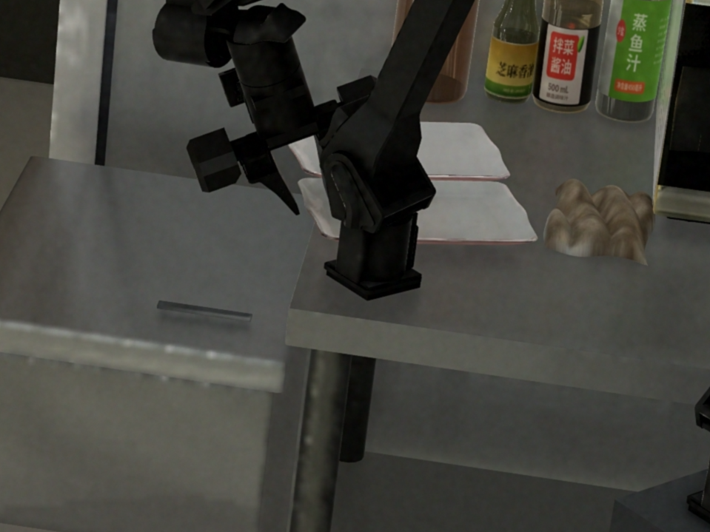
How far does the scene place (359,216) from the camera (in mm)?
2478

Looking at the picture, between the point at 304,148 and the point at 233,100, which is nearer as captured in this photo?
the point at 233,100

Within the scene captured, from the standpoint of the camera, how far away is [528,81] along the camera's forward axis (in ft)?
9.749

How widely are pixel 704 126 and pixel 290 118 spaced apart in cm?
39.2

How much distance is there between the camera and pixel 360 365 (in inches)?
121.97

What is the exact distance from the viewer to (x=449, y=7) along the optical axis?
2.388m

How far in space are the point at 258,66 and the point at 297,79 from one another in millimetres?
43

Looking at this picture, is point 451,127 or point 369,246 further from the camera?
point 451,127

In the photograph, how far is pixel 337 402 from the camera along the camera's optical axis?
2.562 m

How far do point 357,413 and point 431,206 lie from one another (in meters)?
0.474

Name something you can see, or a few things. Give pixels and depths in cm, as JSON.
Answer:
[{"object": "brown cloth", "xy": [582, 211], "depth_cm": 269.4}, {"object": "small dark bottle", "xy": [507, 75], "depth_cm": 296.1}]

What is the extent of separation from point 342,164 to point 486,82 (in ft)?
1.777

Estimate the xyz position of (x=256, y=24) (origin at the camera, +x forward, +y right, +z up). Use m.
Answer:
(2.512, -0.086, 0.212)

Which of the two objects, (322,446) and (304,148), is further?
(304,148)

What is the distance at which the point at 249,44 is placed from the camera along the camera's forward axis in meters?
2.515

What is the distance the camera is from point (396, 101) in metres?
2.449

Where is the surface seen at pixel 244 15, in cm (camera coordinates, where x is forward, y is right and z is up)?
(252.4, -9.7, 22.1)

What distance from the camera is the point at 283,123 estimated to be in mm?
2563
